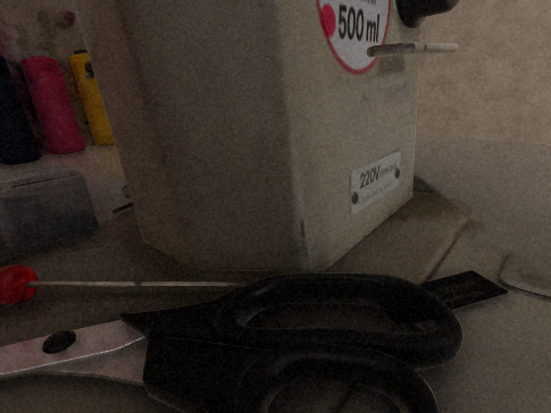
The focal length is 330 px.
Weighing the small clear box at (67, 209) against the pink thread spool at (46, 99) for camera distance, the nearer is the small clear box.
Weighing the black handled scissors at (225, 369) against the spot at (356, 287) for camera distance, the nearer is the black handled scissors at (225, 369).
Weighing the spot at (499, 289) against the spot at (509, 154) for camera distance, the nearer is the spot at (499, 289).
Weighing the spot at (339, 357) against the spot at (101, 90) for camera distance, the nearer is the spot at (339, 357).
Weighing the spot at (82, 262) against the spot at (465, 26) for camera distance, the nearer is the spot at (82, 262).
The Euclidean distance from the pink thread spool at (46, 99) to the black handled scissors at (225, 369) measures 40 cm.
